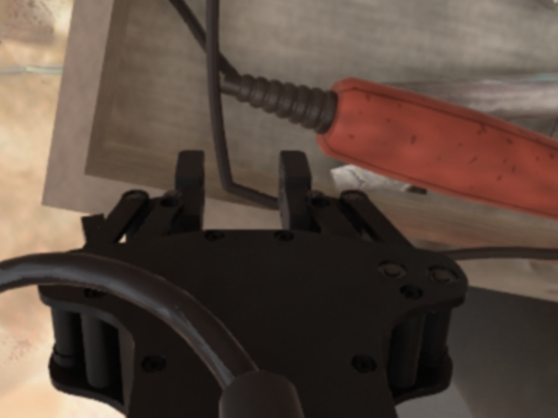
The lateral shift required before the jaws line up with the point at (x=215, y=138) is 0.8 centimetres to the left.
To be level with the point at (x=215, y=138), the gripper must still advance 2.6 centimetres.
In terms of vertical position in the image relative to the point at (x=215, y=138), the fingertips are further down.
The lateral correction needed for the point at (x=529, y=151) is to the right.
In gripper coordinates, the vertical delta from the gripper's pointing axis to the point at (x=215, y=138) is 0.3 centimetres up.
